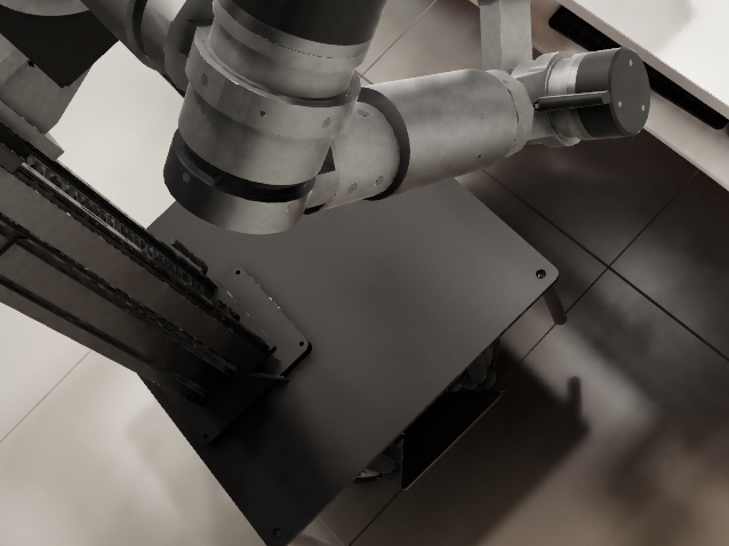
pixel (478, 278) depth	1.31 m.
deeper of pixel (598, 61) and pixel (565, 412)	Pixel (565, 412).
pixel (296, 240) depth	1.41 m.
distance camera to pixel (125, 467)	1.74 m.
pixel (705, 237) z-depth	1.58 m.
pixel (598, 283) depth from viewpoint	1.60 m.
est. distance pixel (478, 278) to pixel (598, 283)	0.37 m.
